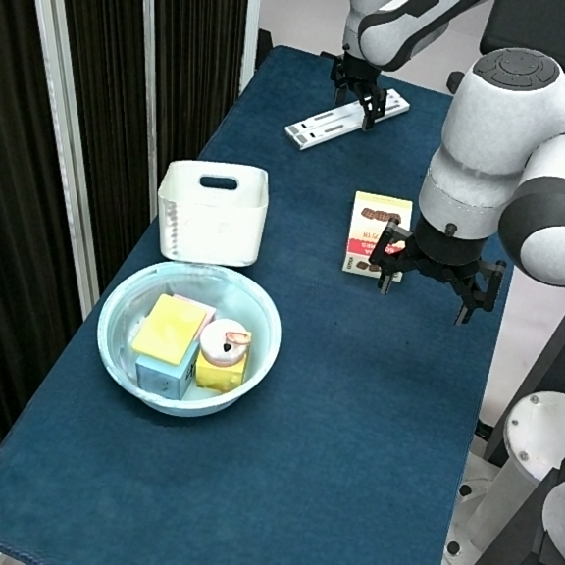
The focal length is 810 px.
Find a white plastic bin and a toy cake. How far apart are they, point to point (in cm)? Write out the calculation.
White plastic bin: at (208, 236), depth ≈ 118.9 cm
Toy cake: at (222, 333), depth ≈ 114.0 cm
Gap across the image ≈ 14.2 cm
Depth gap = 118.9 - 114.0 = 4.9 cm
Straight-line distance = sqrt(gap across the image^2 + depth gap^2) = sqrt(14.2^2 + 4.9^2) = 15.0 cm
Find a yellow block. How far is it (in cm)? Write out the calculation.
Position in the image: (181, 318)
Edges: (147, 318), (192, 342)
Size in the image = sqrt((192 - 147)^2 + (342 - 318)^2) = 51 px
Physical size ≈ 7.6 cm
Distance = focal length * physical size / size in the image = 810 * 7.6 / 51 = 120.7 cm
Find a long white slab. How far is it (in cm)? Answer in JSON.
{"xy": [320, 127], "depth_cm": 157.8}
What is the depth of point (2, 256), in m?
1.175
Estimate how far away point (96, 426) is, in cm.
114.2
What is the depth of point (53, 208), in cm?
125.0
